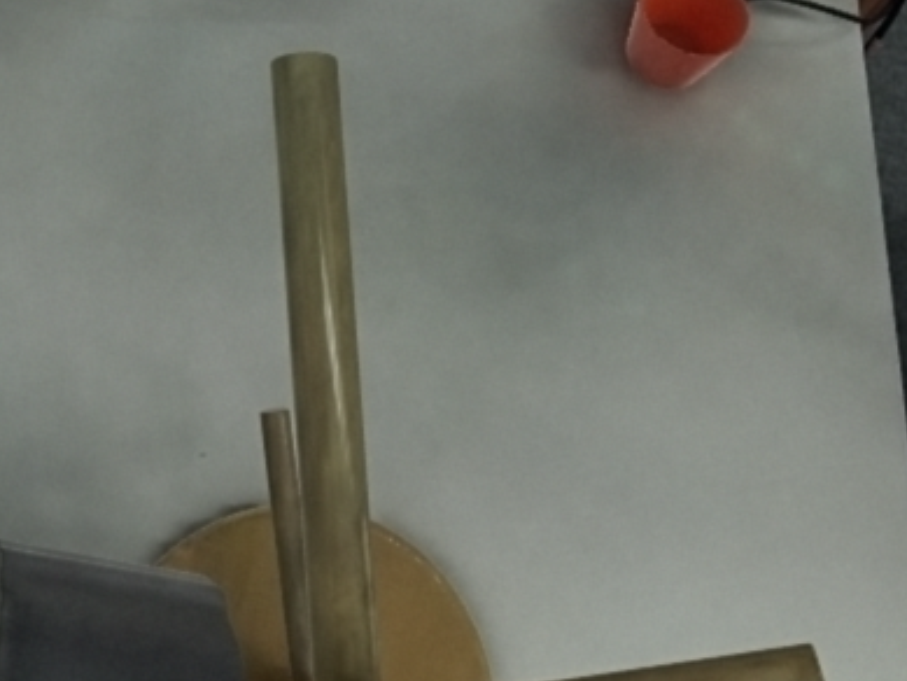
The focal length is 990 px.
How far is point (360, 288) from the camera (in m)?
0.479
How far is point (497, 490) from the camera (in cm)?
44.6
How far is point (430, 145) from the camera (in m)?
0.514
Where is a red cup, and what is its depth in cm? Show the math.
Position in the image: (698, 33)
Endpoints: (634, 16), (745, 32)
Size in the image = √((745 - 634)² + (32 - 16)²) = 112 px
Actual size ≈ 6.0 cm
Depth = focal length · actual size / size in the image = 990 · 6.0 / 112 = 53.0 cm
